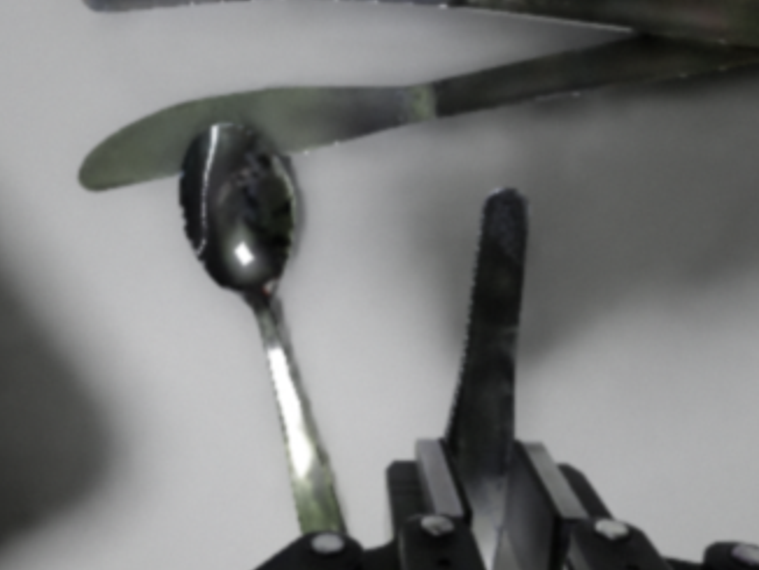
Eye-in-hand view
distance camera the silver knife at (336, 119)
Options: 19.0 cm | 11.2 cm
19.0 cm
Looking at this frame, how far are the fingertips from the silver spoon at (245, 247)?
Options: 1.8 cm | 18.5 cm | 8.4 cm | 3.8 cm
8.4 cm
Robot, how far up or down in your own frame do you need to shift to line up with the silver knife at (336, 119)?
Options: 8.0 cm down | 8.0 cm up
8.0 cm up
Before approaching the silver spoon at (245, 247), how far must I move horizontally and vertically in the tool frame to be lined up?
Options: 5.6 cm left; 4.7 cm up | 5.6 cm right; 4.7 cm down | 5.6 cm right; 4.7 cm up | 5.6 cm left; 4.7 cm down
5.6 cm left; 4.7 cm up
